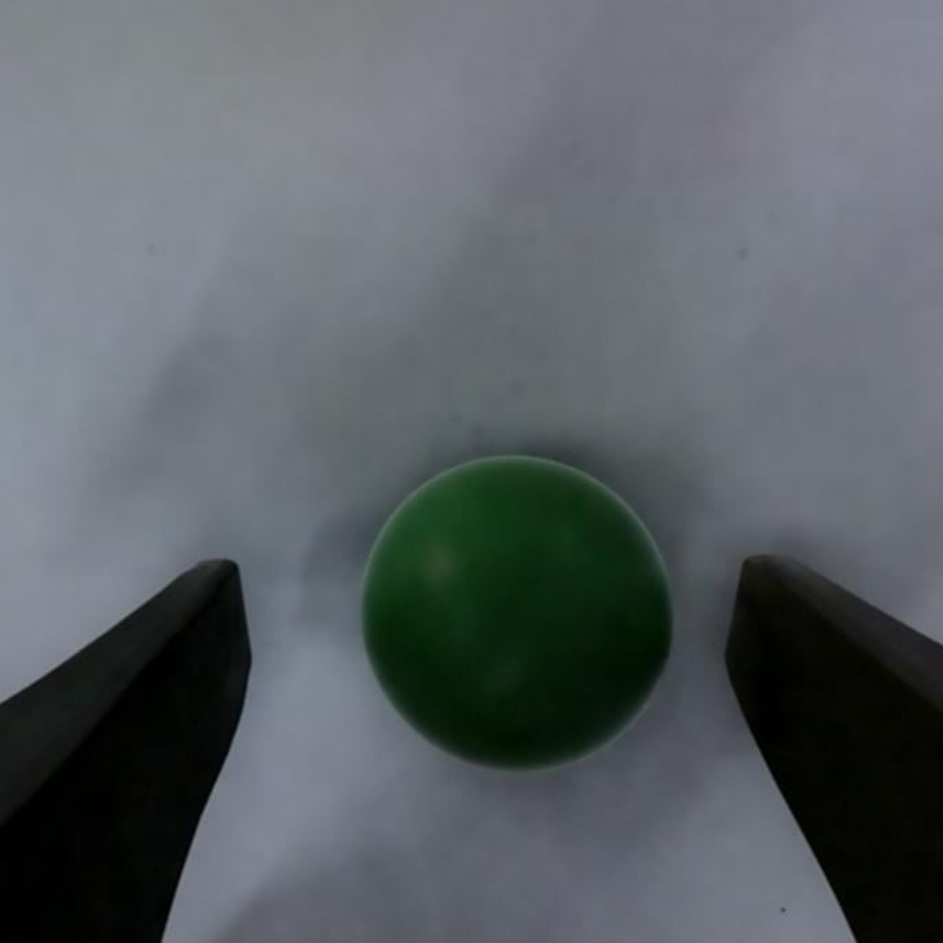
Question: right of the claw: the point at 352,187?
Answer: no

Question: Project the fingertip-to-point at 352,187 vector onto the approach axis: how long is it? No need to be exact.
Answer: ~3 centimetres

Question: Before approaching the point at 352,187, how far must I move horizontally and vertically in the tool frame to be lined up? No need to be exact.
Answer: 2 centimetres to the left, 6 centimetres up

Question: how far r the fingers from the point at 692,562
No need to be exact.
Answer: ~4 centimetres

